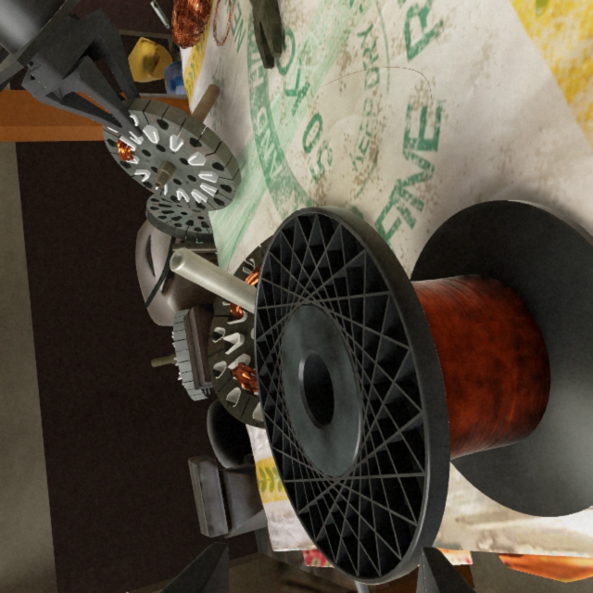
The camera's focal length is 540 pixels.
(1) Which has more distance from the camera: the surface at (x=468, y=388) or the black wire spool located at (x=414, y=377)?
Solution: surface at (x=468, y=388)
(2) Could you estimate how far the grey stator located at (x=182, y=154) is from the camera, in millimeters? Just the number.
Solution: 456
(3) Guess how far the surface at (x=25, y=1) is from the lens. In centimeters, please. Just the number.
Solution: 36.3
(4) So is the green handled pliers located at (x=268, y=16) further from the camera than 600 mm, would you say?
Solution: nope
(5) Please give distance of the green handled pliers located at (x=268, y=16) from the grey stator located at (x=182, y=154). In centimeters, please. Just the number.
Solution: 13.4
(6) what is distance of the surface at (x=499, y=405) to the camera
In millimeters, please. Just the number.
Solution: 175
